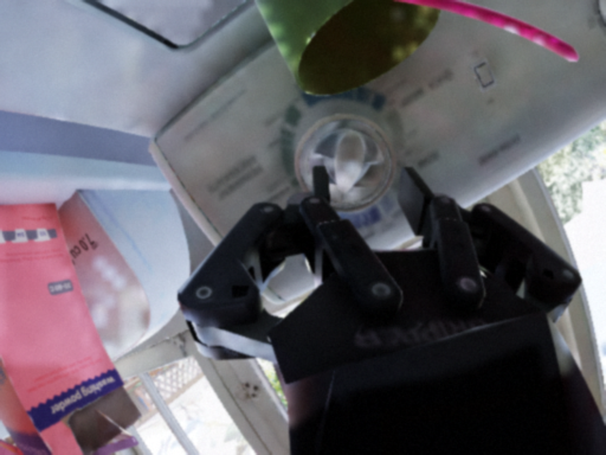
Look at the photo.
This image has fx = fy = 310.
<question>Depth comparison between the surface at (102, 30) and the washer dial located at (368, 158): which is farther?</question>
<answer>That's the washer dial located at (368, 158).</answer>
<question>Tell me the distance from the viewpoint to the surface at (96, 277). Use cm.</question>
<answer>The camera is 29.0 centimetres from the surface at (96, 277).</answer>
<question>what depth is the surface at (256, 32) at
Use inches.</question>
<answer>7.3 inches, roughly.</answer>
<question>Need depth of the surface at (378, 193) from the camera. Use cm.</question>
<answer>The camera is 21.7 centimetres from the surface at (378, 193).</answer>
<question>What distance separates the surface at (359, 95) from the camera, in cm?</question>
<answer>Depth: 19.1 centimetres.</answer>
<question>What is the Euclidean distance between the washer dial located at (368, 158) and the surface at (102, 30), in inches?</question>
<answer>About 6.8 inches.</answer>
